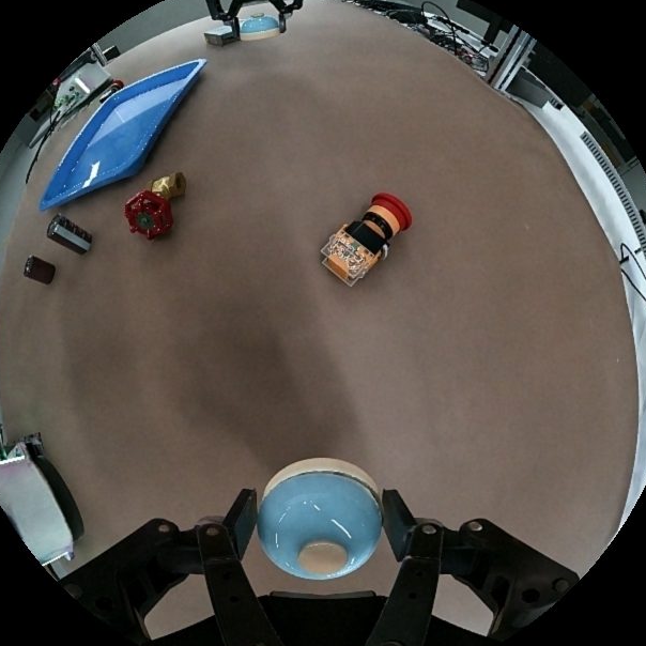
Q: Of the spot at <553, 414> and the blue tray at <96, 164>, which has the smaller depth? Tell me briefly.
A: The spot at <553, 414>, by the look of it.
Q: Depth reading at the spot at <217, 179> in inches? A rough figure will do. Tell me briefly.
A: Roughly 9 inches from the viewpoint.
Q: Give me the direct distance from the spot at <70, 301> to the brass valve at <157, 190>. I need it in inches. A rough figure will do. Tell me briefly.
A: ~7 inches
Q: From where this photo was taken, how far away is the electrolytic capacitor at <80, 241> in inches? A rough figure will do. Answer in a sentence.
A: The camera is 7 inches from the electrolytic capacitor at <80, 241>.
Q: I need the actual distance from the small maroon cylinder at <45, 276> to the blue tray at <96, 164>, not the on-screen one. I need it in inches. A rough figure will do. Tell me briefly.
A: Roughly 8 inches in a straight line.
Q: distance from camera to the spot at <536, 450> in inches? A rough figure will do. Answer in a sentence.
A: It's 7 inches away.
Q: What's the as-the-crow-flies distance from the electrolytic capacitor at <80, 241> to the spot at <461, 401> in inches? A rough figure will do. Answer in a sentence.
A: My estimate is 17 inches.
